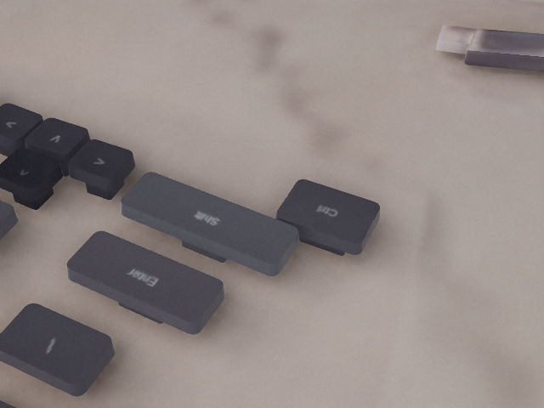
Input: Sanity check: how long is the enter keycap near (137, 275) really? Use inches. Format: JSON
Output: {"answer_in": 1.6}
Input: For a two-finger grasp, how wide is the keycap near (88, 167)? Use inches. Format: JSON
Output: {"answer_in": 0.7}
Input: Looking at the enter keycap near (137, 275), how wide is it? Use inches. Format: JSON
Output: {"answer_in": 0.6}
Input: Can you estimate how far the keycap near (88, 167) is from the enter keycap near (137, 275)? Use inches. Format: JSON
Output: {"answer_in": 1.7}
